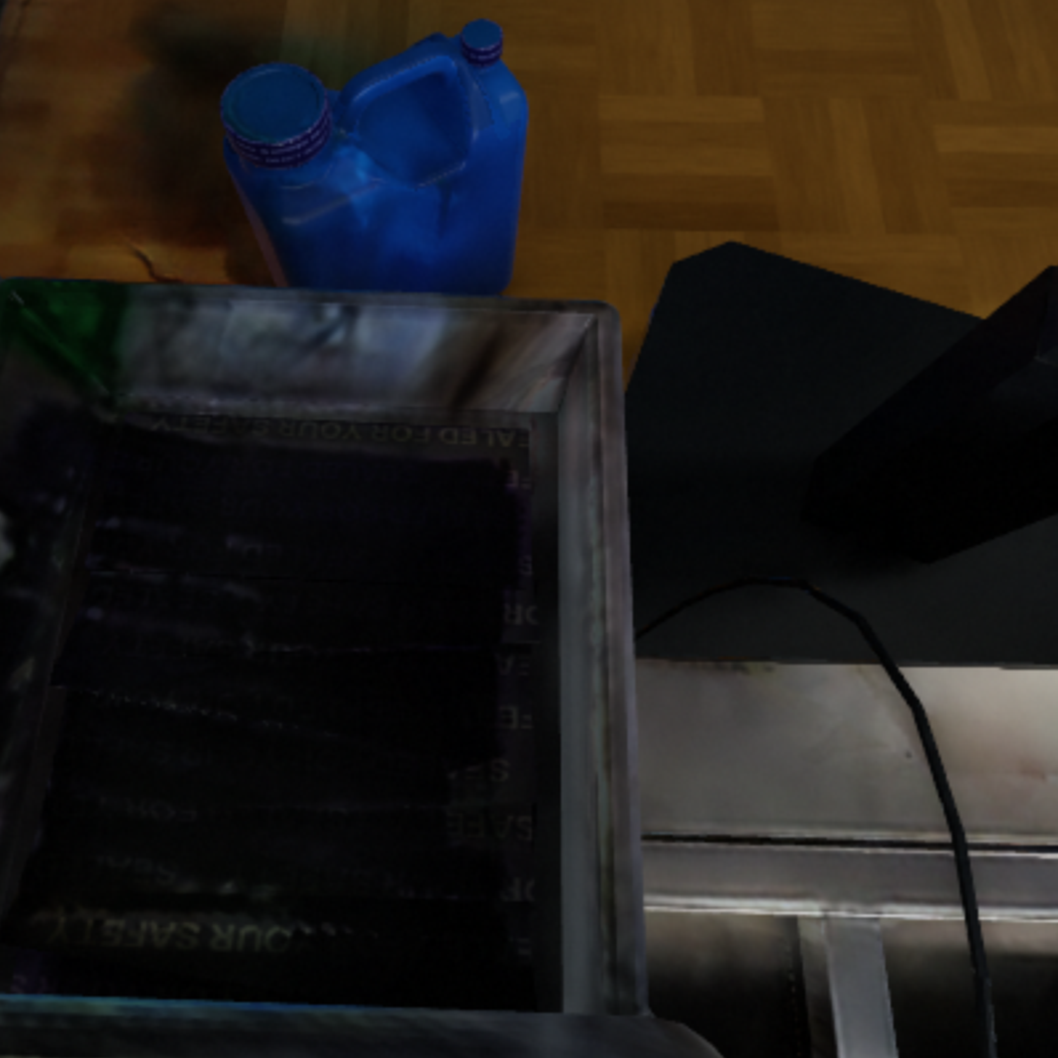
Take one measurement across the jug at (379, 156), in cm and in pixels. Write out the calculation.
Physical span ≈ 36.1 cm
Opposite edges: (223, 156), (523, 156)
Apparent span = 523 - 223 = 300 px
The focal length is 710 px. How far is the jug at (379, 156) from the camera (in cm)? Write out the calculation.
Distance = focal length · physical span / apparent span = 710 · 36.1 / 300 = 85.4 cm
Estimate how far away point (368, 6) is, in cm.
138.9
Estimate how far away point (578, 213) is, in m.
1.233
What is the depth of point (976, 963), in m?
0.276
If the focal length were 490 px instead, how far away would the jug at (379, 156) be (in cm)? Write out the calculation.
Distance = focal length · physical span / apparent span = 490 · 36.1 / 300 = 59.0 cm
